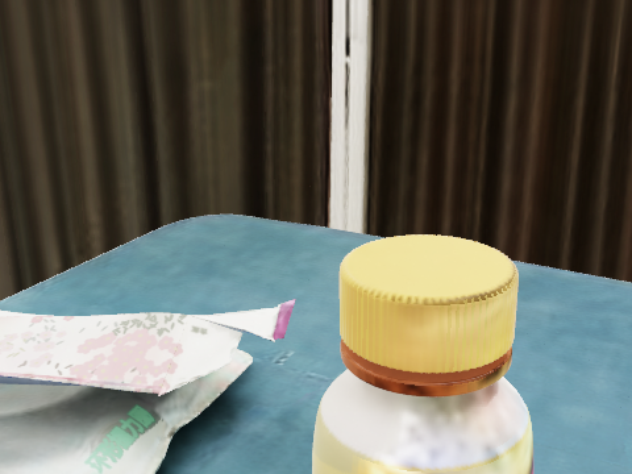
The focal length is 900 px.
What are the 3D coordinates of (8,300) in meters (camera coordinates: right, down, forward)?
(-0.197, 0.041, 0.581)

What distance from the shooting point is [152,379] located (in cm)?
38.3

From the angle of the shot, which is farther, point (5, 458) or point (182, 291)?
point (182, 291)

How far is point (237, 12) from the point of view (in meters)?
1.079

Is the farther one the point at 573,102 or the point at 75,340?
the point at 573,102

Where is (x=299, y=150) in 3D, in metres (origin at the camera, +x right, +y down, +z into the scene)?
(-0.021, -0.109, 1.143)

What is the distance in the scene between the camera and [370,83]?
3.656 feet

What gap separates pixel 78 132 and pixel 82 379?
2.589 feet

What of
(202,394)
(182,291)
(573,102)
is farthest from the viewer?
(573,102)

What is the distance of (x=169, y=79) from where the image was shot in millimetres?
1104

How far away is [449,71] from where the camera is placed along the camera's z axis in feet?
3.480

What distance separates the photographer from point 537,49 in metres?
1.004

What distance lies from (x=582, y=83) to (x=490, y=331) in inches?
34.35

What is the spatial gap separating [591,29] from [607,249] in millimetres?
252

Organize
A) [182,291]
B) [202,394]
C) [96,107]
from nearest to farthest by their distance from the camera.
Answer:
[202,394]
[182,291]
[96,107]

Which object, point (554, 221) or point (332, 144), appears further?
point (332, 144)

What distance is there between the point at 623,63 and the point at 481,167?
20.4 centimetres

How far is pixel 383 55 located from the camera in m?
1.094

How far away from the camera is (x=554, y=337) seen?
522 millimetres

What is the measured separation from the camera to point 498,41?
3.352 ft

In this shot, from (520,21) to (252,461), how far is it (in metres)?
0.731

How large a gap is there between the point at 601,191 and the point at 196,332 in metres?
0.732

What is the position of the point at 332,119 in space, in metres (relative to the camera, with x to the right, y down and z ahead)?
(0.021, -0.147, 1.123)
